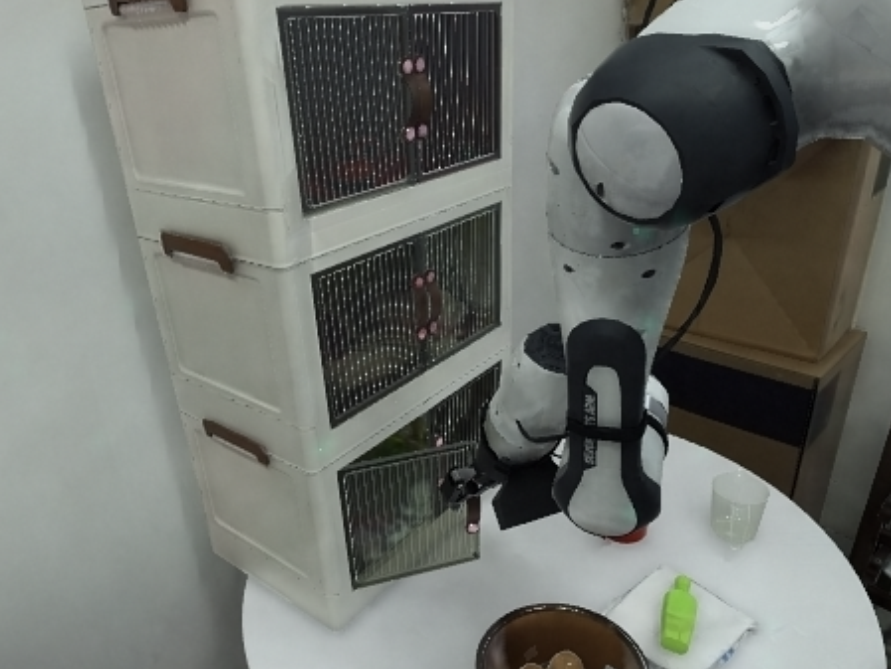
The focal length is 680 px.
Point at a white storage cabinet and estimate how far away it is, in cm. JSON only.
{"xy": [322, 199], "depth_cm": 74.9}
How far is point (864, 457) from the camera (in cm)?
185.9
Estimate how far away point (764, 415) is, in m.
1.60
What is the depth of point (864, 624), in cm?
90.6
